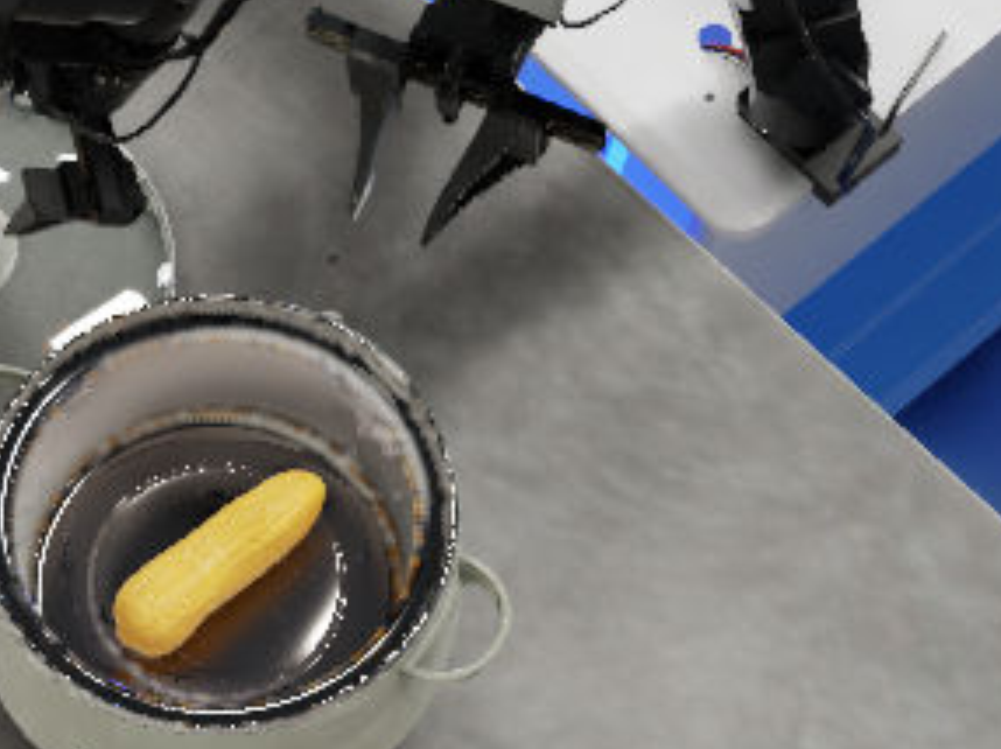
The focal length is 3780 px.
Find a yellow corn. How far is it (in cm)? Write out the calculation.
Location: (194, 589)
Opposite edges: (120, 640), (314, 474)
Span in the image = √((314 − 120)² + (640 − 474)²) = 255 px
True span ≈ 13.3 cm
Depth = focal length × true span / span in the image = 3780 × 13.3 / 255 = 197.2 cm
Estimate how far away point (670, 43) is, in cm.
211.5
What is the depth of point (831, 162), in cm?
207.2
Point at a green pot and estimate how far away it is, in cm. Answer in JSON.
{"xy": [309, 666], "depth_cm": 190.8}
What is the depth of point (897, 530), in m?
1.99
